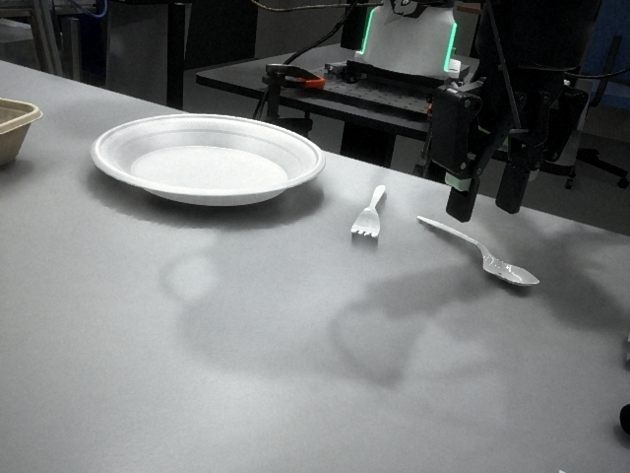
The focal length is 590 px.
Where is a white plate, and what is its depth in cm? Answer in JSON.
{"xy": [184, 144], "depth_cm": 64.8}
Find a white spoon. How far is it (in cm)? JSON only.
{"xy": [507, 275], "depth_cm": 47.8}
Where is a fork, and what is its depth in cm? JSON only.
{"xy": [369, 228], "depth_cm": 52.1}
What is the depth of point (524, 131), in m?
0.446
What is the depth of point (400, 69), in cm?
95.7
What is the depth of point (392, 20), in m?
0.949
